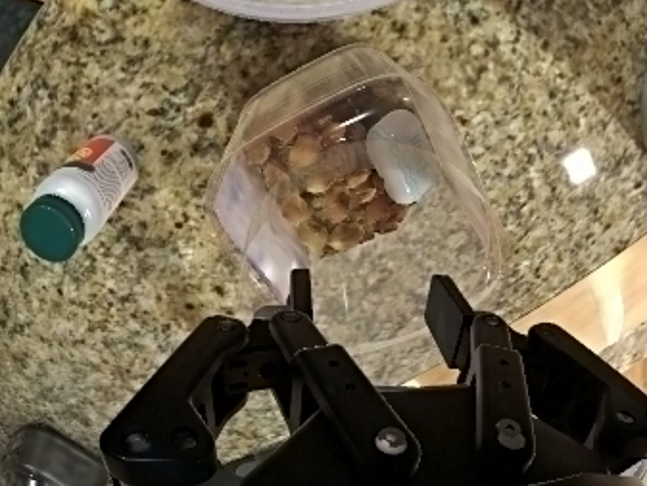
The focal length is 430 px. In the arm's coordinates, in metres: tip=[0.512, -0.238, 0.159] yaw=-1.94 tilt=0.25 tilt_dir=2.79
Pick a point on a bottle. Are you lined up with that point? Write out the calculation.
Bottle: pixel (79, 183)
Where the gripper would land: (344, 175)
Gap right in the picture ≈ -0.160 m
Gap up in the picture ≈ 0.010 m
Picture right, in the arm's axes = (cos(yaw), sin(yaw)) = (cos(-1.94), sin(-1.94)) = (-0.361, -0.933)
Picture up, in the arm's axes = (-sin(yaw), cos(yaw)) = (0.933, -0.361)
Move = gap right × picture right + gap up × picture up = -0.160 × (-0.361, -0.933) + 0.010 × (0.933, -0.361) = (0.067, 0.146) m
Goal = tip + move = (0.512, -0.238) + (0.067, 0.146) = (0.579, -0.092) m
Distance to move = √(0.067² + 0.146²) = 0.161 m
Lined up (within 0.02 m)? 0.161 ≥ 0.02, so no
